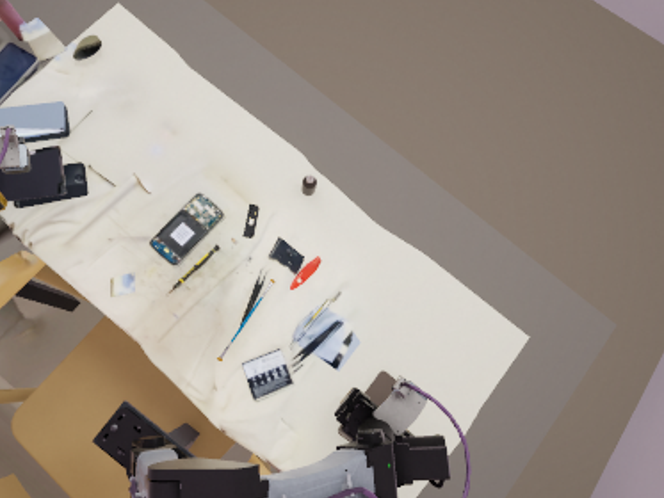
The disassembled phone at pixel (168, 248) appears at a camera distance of 0.949 m.
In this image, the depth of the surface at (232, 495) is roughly 0.487 m.
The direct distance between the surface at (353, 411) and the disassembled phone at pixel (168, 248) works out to 0.440 m.
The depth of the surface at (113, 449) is 0.858 m.
